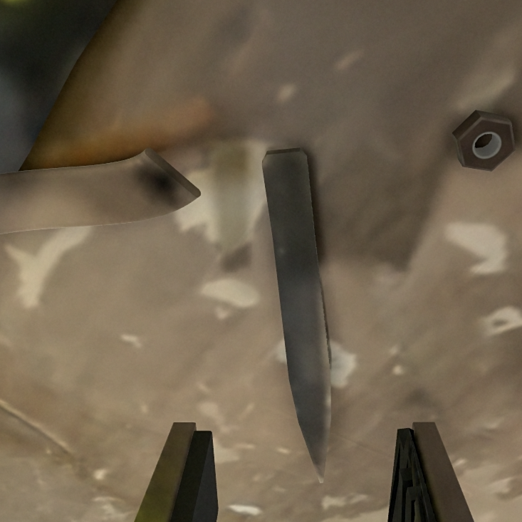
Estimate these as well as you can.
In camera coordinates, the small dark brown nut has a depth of 4in.
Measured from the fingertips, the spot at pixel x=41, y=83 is 3in away.
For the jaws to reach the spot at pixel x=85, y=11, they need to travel 2in to the left, 3in up and 1in forward.
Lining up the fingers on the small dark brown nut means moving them 1in to the right and 2in up.
